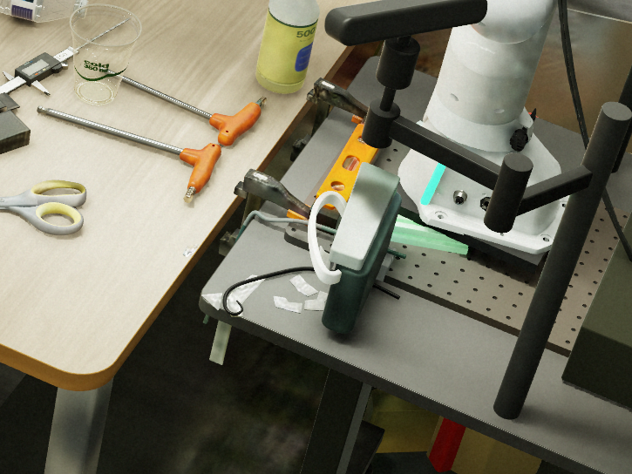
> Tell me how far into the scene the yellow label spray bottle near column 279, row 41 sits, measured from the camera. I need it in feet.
8.7
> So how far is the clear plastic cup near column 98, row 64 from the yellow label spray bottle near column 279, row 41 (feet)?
0.8
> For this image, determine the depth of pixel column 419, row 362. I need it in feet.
7.5
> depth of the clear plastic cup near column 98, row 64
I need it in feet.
8.3
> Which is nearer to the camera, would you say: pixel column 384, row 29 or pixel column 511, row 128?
pixel column 384, row 29
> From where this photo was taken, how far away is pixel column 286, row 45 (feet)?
8.7
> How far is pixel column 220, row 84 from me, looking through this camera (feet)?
8.8
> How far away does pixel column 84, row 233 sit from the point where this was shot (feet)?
7.9
